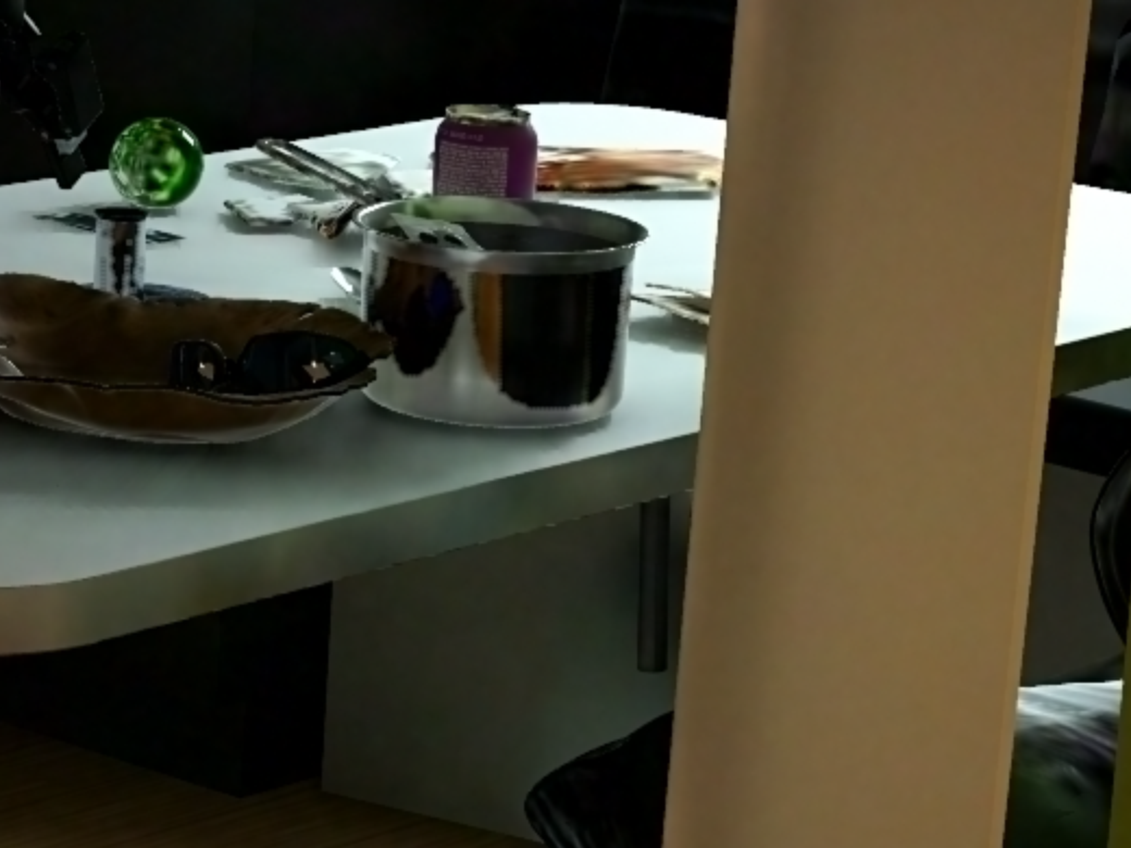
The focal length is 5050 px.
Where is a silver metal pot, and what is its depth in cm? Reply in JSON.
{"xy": [499, 348], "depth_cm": 286.0}
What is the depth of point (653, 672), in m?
4.320
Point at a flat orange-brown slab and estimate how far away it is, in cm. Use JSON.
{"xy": [555, 159], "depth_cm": 366.3}
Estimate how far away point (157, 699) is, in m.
4.664
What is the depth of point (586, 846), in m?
2.327
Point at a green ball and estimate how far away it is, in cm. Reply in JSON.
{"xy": [166, 155], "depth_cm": 344.8}
